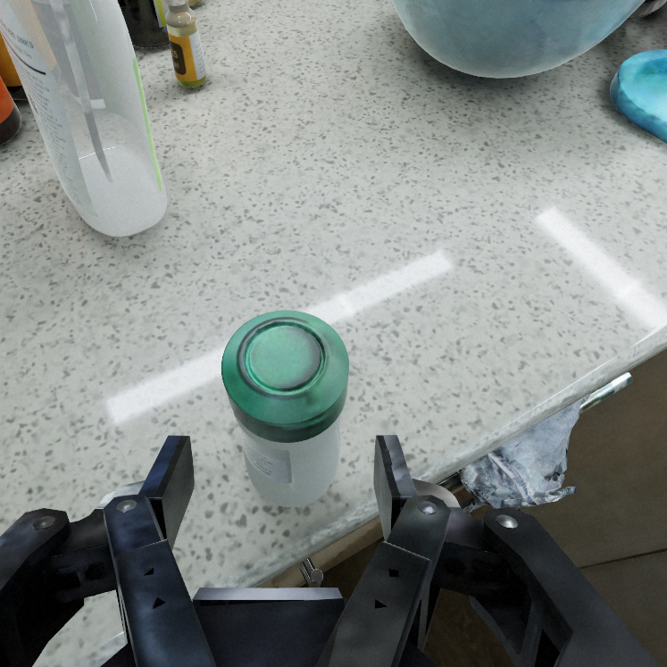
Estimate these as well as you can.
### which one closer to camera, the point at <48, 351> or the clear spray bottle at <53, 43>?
The clear spray bottle at <53, 43>, I think.

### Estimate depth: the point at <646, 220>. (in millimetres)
The camera is 349 millimetres from the point at <646, 220>.

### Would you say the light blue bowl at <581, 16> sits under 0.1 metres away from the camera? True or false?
False.

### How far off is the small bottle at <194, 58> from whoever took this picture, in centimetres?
Around 38.8 centimetres.

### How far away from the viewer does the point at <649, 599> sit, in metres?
0.744 metres, roughly.

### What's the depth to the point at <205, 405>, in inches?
It's 10.1 inches away.

